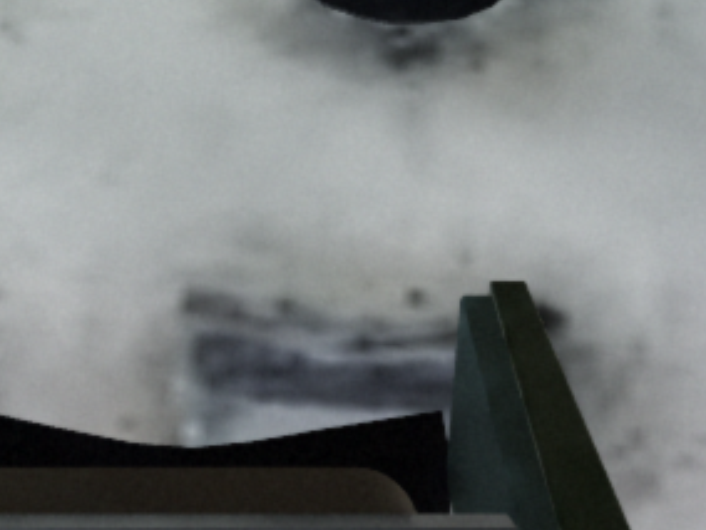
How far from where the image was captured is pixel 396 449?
0.171m

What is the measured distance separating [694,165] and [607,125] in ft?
0.046

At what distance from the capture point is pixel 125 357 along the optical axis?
9.18 inches

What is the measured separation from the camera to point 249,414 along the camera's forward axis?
232 mm

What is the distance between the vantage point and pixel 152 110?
24.4 cm

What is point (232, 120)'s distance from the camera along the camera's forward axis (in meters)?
0.245

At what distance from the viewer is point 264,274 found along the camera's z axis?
0.238 metres

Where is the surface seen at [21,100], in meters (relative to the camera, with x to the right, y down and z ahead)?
(-0.050, -0.025, 0.243)

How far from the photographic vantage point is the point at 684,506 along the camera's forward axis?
23.3cm

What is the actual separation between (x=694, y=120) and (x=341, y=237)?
0.187 feet

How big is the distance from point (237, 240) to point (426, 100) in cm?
3.6

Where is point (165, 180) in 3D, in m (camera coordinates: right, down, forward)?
(-0.028, -0.013, 0.241)

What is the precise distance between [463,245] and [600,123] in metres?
0.029

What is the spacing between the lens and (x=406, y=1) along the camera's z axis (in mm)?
251

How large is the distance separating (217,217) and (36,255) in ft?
0.090

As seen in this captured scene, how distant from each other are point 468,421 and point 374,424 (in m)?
0.018

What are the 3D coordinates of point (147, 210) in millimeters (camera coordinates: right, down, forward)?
(-30, -8, 240)

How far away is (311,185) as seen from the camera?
9.56 inches
